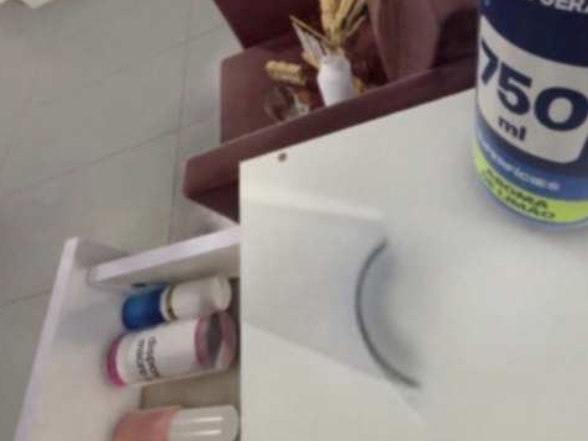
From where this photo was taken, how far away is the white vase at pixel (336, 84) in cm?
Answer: About 73.8 centimeters from the camera.
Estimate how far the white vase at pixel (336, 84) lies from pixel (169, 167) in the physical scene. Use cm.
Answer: It's about 121.0 centimeters.
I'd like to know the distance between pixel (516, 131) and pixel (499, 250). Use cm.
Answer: Around 8.7 centimeters.
